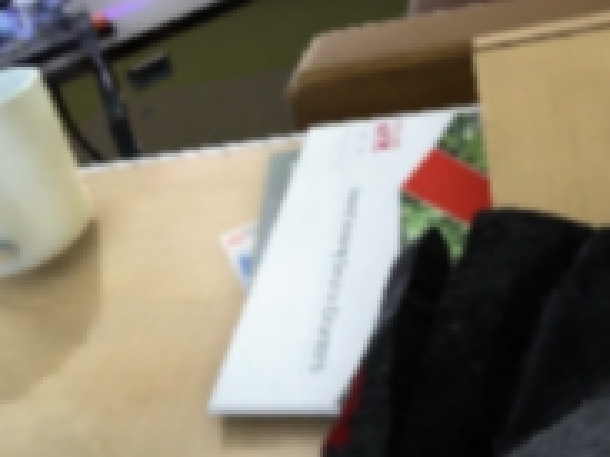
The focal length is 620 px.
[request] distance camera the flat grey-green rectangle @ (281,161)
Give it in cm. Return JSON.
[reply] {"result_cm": 38.0}
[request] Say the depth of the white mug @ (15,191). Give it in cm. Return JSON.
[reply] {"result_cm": 32.8}
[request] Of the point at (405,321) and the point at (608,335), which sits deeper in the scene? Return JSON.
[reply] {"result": "point at (405,321)"}
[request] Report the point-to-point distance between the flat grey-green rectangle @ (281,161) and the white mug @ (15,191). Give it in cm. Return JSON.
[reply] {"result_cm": 15.1}
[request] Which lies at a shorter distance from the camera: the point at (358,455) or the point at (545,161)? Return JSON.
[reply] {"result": "point at (358,455)"}
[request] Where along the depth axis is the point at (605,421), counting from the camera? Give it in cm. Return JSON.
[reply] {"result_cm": 12.0}
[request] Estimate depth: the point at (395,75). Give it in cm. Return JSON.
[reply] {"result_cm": 48.4}
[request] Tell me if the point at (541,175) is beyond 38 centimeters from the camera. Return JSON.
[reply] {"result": false}
